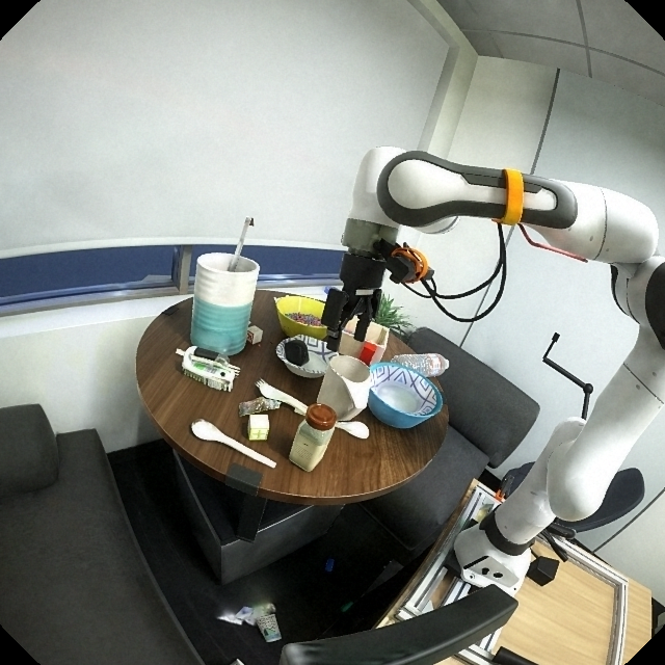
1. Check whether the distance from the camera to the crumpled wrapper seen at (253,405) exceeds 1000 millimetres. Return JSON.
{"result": false}
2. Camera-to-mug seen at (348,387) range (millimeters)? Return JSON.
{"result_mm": 510}
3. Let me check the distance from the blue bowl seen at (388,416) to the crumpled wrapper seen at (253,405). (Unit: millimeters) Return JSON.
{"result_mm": 253}
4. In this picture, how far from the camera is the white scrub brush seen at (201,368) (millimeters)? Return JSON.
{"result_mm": 534}
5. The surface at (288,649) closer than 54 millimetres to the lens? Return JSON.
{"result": false}
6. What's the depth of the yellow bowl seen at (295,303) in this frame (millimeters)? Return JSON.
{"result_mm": 866}
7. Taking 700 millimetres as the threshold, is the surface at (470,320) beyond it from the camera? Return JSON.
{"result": false}
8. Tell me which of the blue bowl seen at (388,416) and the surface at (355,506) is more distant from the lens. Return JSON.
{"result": "surface at (355,506)"}
